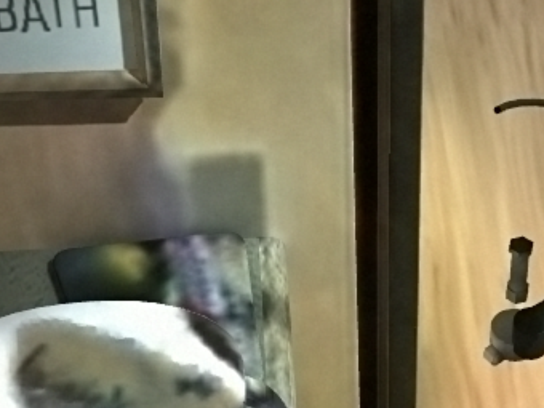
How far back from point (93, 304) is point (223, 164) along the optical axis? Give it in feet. approx. 1.2 ft
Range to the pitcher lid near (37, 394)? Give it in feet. approx. 4.6 ft
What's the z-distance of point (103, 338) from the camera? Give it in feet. approx. 4.7 ft
